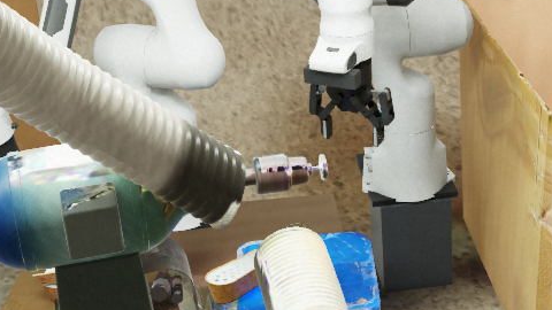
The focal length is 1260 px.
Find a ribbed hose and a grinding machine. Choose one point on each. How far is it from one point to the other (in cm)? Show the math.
Ribbed hose: at (114, 116), depth ≈ 157.4 cm
Grinding machine: at (35, 196), depth ≈ 169.4 cm
Gap in the image plane ≈ 16.0 cm
Depth gap = 169.4 − 157.4 = 12.0 cm
Straight-line distance = √(gap in the image plane² + depth gap²) = √(16.0² + 12.0²) = 20.0 cm
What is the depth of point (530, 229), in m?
2.227
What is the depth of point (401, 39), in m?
2.304
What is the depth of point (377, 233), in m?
2.550
